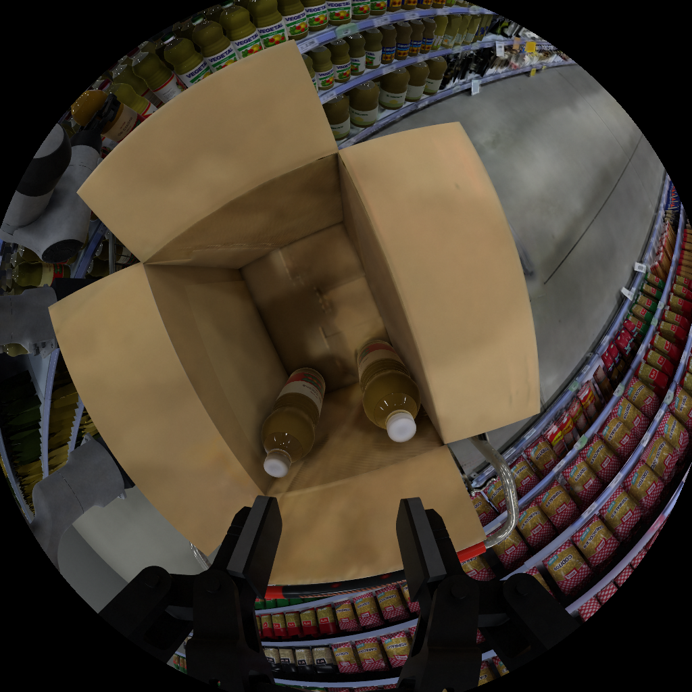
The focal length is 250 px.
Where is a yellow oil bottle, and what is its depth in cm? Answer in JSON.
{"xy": [294, 417], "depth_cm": 32.1}
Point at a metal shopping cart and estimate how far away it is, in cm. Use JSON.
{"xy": [501, 467], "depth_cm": 29.1}
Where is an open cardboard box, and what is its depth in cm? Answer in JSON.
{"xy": [221, 326], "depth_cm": 33.8}
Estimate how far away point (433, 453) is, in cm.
24.9
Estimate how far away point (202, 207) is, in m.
0.184
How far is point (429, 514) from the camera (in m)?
0.074
